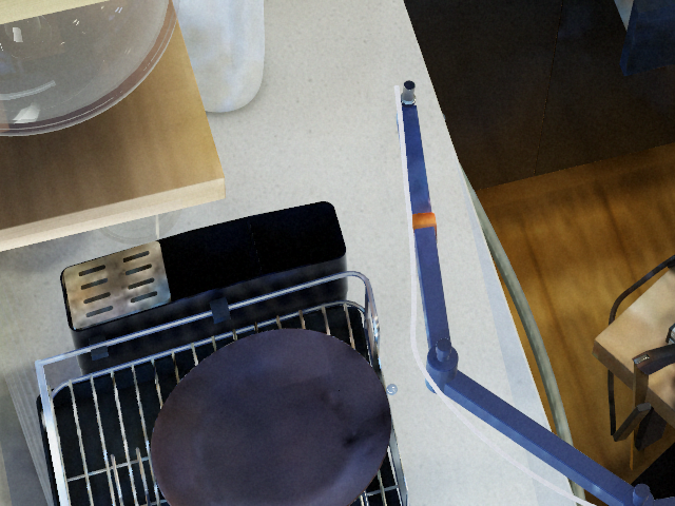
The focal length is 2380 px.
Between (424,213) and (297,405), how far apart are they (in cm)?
35.3

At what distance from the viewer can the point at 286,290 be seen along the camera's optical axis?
94.28 inches

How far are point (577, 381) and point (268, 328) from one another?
3.799 ft

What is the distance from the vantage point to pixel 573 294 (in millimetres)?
3601

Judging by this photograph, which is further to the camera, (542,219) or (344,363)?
(542,219)

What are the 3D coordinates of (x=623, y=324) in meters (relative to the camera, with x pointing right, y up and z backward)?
(0.332, -0.083, -2.761)

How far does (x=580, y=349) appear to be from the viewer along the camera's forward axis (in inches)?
140.14

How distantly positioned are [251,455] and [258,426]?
0.03m

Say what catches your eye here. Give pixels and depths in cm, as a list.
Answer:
- dark purple plate (336,413): 236.9 cm
- curved gray-green bar (519,305): 267.0 cm

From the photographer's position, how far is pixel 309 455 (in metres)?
2.34

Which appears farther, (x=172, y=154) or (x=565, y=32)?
(x=565, y=32)

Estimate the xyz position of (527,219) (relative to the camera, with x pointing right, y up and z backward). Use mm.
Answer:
(293, 51, -3658)

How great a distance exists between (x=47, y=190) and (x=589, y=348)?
1.66m

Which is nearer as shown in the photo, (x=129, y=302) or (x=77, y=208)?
(x=77, y=208)

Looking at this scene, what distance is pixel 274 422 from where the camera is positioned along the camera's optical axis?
236.6 cm

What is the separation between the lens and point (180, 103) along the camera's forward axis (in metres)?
2.07

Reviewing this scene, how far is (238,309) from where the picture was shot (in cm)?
242.4

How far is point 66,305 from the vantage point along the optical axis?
2.37 meters
